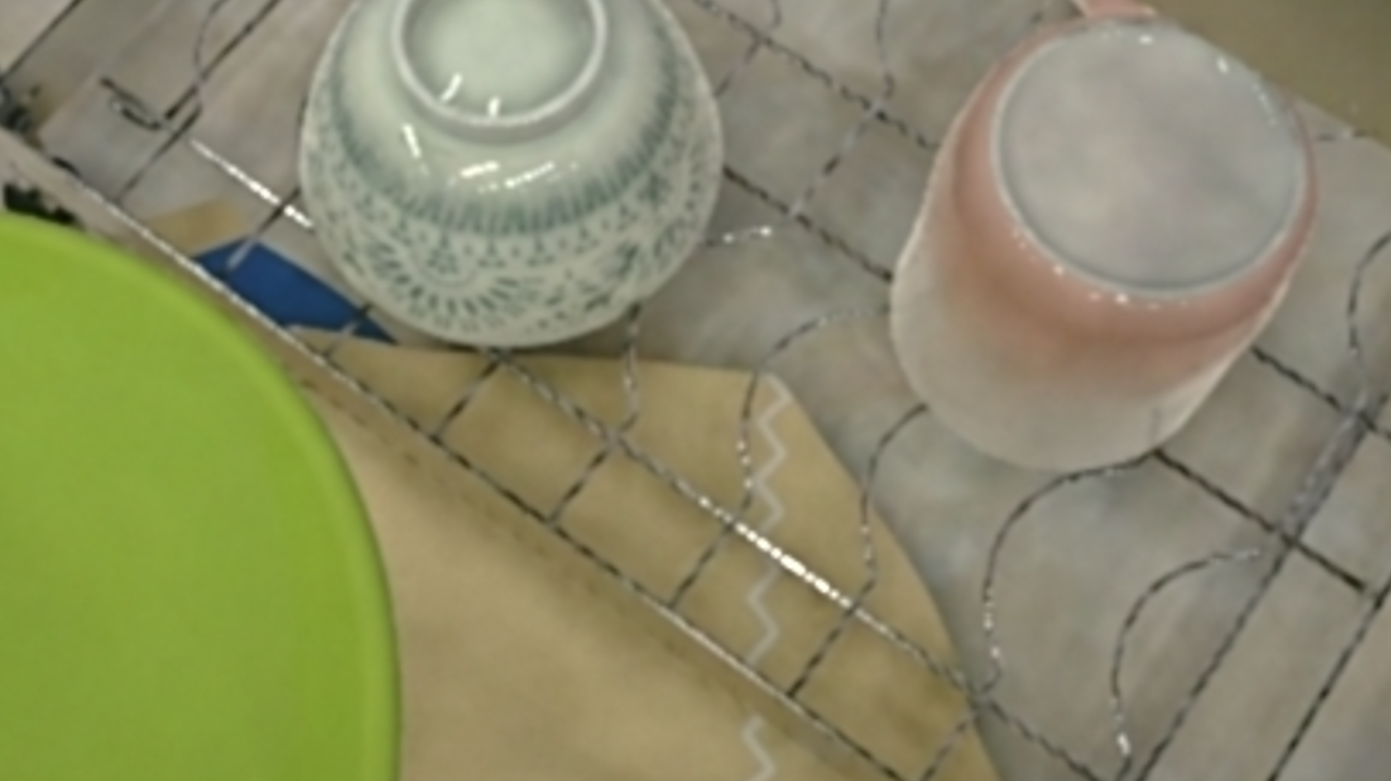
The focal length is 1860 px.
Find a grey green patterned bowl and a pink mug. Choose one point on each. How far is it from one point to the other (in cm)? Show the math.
Grey green patterned bowl: at (498, 80), depth ~ 45.8 cm
Pink mug: at (1142, 217), depth ~ 40.9 cm
Difference in the image plane ~ 14.8 cm
Depth difference = 45.8 - 40.9 = 4.9 cm
Total distance = sqrt(difference in the image plane**2 + depth difference**2) = sqrt(14.8**2 + 4.9**2) = 15.6 cm
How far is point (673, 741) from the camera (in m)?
0.493
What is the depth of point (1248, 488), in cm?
53.4
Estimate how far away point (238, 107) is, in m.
0.580
